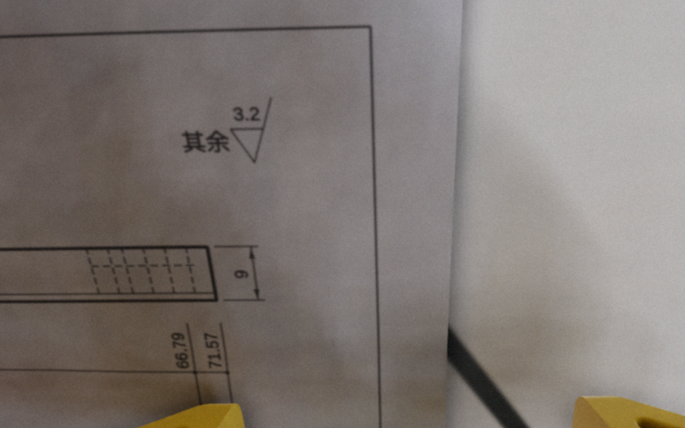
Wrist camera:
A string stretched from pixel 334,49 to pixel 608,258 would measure 1.9 in.
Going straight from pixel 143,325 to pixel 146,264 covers 0.4 in.
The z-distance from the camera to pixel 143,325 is 3.7 in.
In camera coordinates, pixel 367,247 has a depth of 3.3 in.
